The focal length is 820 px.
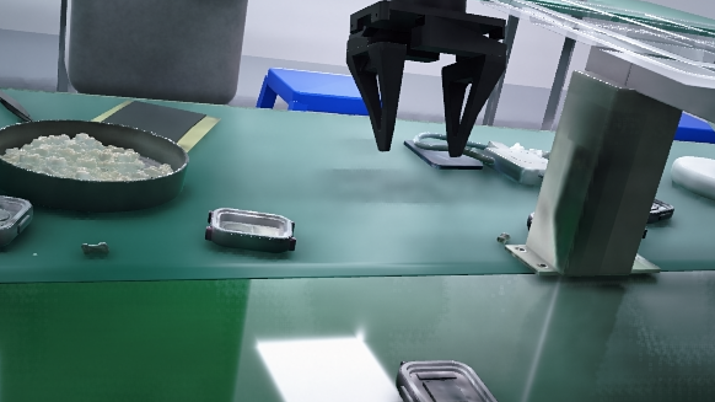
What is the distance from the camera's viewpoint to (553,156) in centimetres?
50.7

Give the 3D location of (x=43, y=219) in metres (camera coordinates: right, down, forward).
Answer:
(-0.169, 0.010, 0.452)

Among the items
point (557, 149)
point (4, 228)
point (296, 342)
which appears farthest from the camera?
point (557, 149)

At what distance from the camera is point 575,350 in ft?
1.367

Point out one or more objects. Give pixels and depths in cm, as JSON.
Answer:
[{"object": "metal shelf support", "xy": [616, 110], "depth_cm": 46.1}, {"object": "clear tray", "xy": [645, 33], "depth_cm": 39.3}]

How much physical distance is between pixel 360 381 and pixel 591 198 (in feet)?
0.662

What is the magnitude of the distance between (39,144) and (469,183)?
1.041ft

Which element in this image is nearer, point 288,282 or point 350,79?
point 288,282

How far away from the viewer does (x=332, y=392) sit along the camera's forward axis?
34.4cm

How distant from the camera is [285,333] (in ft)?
1.259

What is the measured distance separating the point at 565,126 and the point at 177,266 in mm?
245

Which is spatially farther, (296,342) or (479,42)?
(479,42)

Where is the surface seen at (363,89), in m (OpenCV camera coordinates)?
(0.004, -0.083, 0.609)

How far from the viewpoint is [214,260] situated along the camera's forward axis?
1.445 feet

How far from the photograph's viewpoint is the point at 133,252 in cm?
43.2

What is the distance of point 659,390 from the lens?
0.392 metres

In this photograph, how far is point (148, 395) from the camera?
1.054 feet

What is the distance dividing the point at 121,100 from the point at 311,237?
0.288 metres
